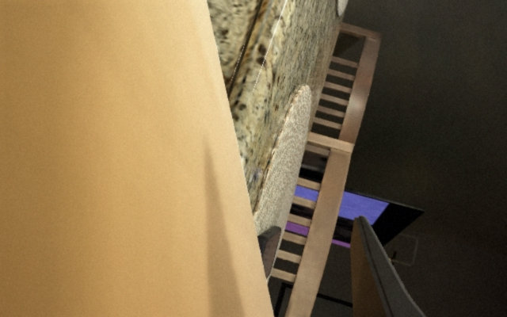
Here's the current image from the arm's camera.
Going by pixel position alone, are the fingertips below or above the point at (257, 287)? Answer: above
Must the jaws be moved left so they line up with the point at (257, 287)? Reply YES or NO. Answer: NO
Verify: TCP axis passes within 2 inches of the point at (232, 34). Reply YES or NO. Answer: NO
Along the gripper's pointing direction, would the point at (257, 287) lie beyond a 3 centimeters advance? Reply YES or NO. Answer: YES
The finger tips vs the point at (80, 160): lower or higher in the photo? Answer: lower
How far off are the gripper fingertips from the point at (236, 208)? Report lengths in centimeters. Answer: 10.1 centimeters
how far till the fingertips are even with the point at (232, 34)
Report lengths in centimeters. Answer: 35.4 centimeters
